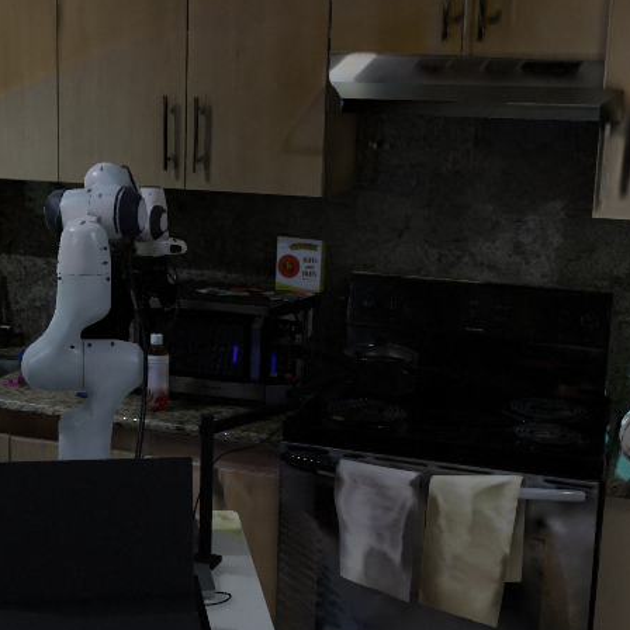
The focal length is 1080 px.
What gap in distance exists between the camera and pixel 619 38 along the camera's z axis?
8.364 ft

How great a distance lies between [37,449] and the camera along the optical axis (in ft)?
9.668

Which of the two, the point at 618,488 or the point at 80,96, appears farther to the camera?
the point at 80,96

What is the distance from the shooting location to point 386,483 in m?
2.483

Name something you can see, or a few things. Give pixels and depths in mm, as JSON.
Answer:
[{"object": "black stand", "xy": [125, 582], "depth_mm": 1772}]

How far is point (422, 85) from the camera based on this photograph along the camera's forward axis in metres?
2.700

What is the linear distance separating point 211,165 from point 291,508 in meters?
0.958

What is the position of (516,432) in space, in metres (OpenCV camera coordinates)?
(0.477, 0.278, 2.583)

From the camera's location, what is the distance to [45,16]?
301.2 centimetres

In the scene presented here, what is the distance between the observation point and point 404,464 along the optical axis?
254.4 centimetres

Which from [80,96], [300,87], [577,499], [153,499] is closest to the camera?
[153,499]

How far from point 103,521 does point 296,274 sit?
144.1 cm

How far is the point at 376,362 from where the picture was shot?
285.5 cm

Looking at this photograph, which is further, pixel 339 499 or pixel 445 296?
pixel 445 296

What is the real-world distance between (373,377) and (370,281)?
352 mm

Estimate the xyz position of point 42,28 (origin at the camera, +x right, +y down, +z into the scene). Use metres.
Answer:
(-0.771, -0.811, 3.021)

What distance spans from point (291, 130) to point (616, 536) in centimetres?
129.6

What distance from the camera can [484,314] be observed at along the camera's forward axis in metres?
3.007
